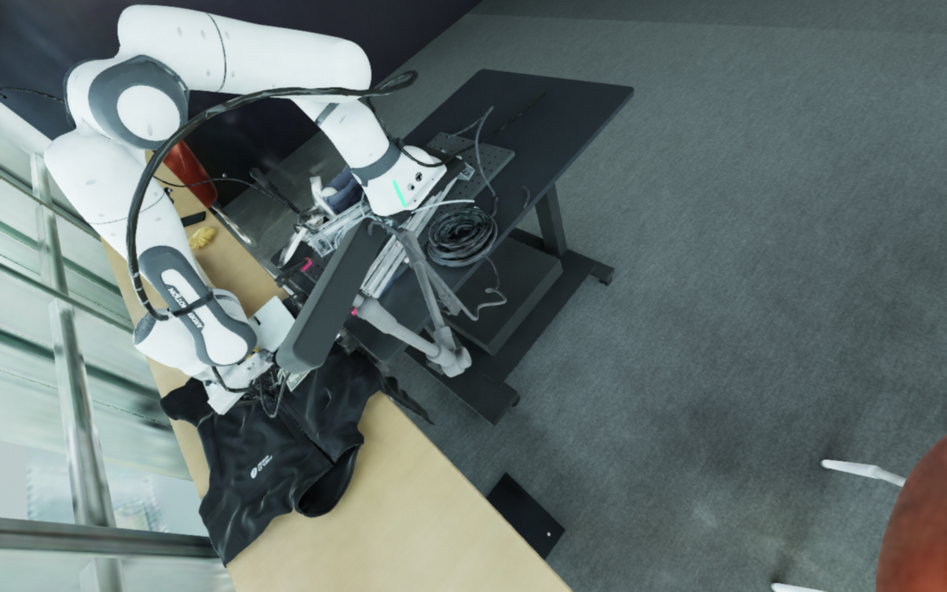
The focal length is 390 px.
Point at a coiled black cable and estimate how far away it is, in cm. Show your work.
Pixel: (447, 224)
Edge pixels: (429, 237), (496, 237)
Size in the image = 496 − 429 = 67 px
True size ≈ 15.9 cm
Distance from the camera = focal length × true size / size in the image = 390 × 15.9 / 67 = 92.6 cm
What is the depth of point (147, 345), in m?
0.717
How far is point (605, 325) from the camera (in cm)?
162.3
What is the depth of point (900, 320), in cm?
130.6
